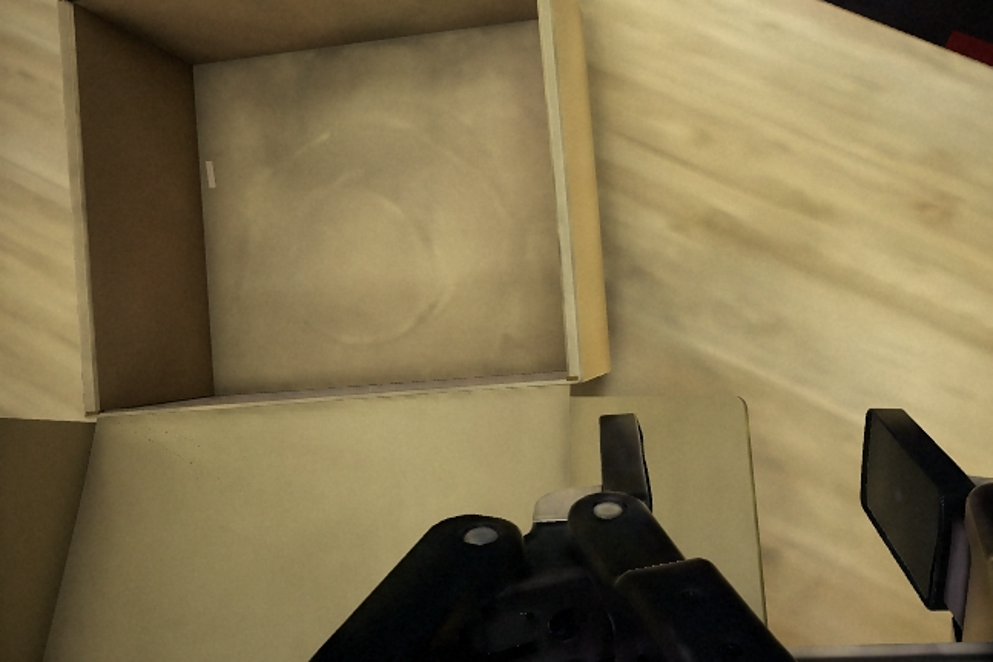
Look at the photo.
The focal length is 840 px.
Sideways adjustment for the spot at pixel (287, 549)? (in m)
0.126 left
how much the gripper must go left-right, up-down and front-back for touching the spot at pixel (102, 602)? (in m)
0.185 left / 0.085 down / 0.070 forward
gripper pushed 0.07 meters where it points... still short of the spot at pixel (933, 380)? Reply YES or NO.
YES
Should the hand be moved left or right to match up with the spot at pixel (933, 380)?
right
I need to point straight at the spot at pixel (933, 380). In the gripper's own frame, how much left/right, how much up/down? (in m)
0.097 right / 0.036 down
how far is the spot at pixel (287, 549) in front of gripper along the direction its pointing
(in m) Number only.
0.073
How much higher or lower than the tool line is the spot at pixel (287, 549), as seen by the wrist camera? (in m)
0.068 down
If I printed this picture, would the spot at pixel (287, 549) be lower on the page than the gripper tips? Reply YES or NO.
YES
